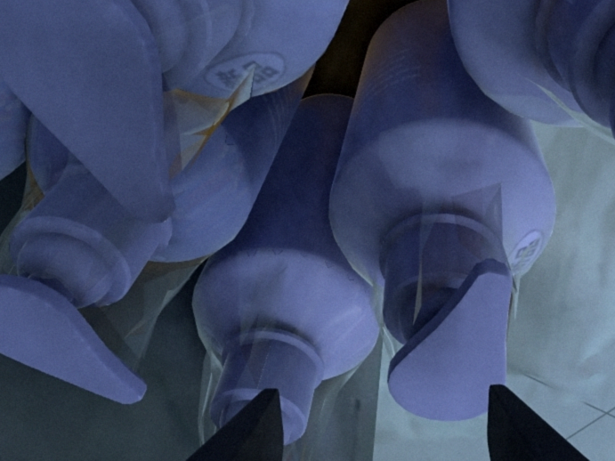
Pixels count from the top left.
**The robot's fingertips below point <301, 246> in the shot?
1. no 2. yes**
2. yes

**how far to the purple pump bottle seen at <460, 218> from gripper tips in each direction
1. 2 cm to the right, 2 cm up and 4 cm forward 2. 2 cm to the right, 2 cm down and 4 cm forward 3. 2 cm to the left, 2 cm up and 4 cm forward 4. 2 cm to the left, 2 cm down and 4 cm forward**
1. 2 cm to the right, 2 cm up and 4 cm forward

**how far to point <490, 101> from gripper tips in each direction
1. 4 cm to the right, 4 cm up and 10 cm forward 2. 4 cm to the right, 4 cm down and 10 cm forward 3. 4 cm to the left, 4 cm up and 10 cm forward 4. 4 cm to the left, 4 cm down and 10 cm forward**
1. 4 cm to the right, 4 cm up and 10 cm forward

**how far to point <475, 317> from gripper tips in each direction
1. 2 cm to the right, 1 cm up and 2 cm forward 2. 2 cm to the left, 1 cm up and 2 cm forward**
1. 2 cm to the right, 1 cm up and 2 cm forward

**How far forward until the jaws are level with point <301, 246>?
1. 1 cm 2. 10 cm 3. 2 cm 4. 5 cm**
2. 10 cm

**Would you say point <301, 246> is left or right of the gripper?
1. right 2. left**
2. left

